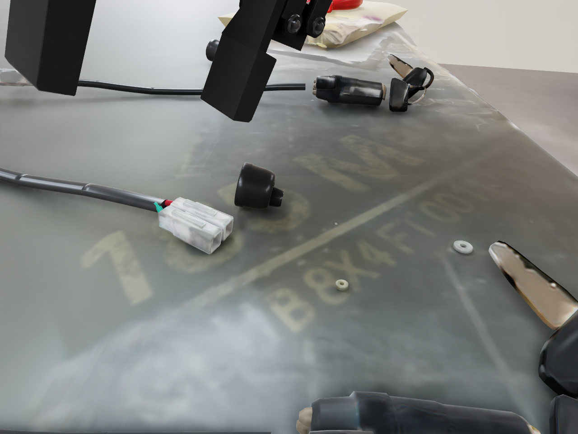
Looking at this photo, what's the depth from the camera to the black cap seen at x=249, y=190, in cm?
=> 18 centimetres
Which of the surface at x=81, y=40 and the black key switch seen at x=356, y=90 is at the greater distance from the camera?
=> the black key switch seen at x=356, y=90
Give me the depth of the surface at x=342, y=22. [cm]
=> 51 centimetres
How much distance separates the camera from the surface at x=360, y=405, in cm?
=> 9 centimetres
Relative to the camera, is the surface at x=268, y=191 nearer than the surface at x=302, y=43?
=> no
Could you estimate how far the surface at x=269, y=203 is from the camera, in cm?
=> 19 centimetres
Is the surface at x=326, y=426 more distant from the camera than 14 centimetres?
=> no
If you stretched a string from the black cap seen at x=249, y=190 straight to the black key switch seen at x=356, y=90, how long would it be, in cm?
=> 16 centimetres
